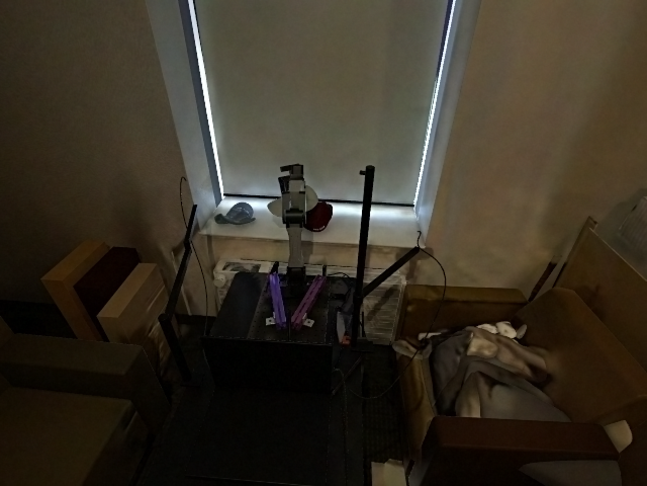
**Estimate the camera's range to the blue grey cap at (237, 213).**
1.90m

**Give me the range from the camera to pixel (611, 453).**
1.07m

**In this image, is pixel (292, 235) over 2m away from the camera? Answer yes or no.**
no

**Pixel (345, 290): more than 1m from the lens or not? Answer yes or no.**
yes

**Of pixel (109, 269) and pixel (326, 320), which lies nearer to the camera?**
pixel (326, 320)

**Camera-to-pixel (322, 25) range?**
1.58m

